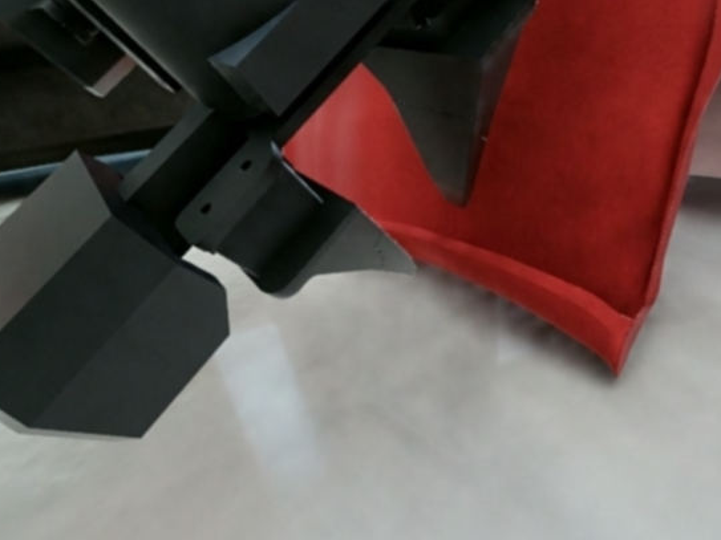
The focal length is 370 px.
- Depth reading at the spot at (630, 60)?
- The depth is 0.113 m.
- For this image, determine the depth of the spot at (335, 165).
- It's about 0.287 m away.
- Find the distance between the spot at (483, 421) and the camera.
- Estimated at 0.110 m.
- What is the distance between the spot at (335, 165) and the spot at (630, 60), measured point to point?
- About 0.205 m apart.
- How much distance separates the camera from the spot at (604, 64)?
- It's roughly 0.117 m from the lens.
